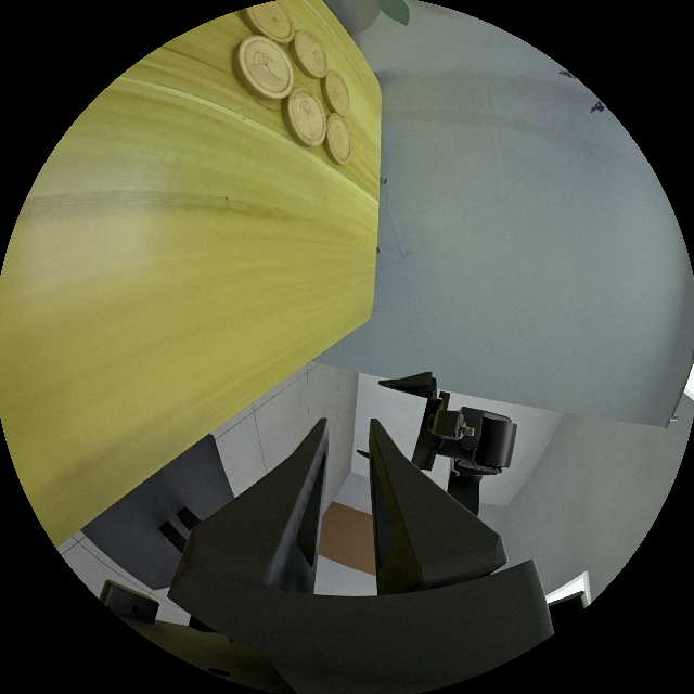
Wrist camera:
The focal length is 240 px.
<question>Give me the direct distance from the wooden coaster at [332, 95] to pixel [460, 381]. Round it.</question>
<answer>Approximately 60 cm</answer>
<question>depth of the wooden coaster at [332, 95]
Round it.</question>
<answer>Approximately 19 cm</answer>
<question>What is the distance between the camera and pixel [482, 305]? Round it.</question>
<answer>Approximately 46 cm</answer>
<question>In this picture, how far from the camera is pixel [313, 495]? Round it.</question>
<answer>Approximately 8 cm</answer>
